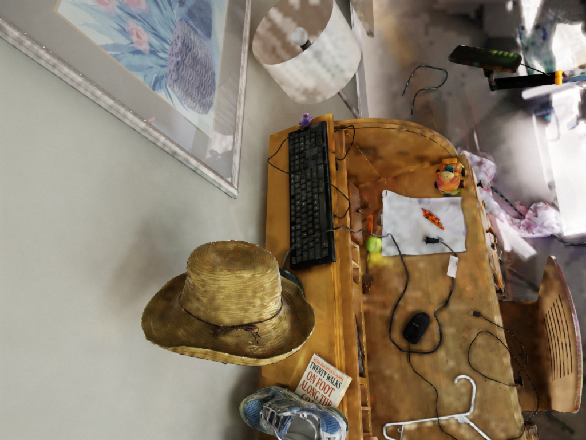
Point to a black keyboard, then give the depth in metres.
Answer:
(305, 224), 1.123 metres

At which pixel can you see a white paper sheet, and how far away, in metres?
[406, 234], 1.433 metres

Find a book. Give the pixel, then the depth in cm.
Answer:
(330, 381), 92.7 cm

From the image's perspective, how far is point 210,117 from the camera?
3.786 feet

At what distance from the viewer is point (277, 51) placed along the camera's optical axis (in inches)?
61.22

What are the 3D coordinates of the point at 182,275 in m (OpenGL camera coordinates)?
(-0.230, -0.115, -0.845)

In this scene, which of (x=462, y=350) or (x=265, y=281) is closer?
(x=265, y=281)

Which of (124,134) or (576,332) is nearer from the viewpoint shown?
(124,134)

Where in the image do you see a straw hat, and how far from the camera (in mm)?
(189, 313), 698 mm

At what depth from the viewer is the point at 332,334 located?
3.227ft

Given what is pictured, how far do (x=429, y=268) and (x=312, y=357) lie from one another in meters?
0.577

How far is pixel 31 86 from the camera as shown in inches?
29.10

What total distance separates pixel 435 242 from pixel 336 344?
57.2 centimetres

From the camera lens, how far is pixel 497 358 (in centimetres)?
114.9

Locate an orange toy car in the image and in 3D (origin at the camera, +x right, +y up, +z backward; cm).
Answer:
(451, 186), at (53.2, 11.3, -136.2)

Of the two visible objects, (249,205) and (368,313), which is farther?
(368,313)

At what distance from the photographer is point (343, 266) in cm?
109.3

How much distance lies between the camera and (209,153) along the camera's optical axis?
1.109 m

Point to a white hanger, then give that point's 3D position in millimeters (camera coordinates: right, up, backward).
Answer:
[460, 416], at (470, -552, -1138)

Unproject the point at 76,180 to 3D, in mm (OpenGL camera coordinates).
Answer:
(-414, 76, -776)

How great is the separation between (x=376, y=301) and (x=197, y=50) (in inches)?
38.66

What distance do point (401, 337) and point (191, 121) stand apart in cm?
92.1

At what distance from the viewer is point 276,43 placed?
153.7cm
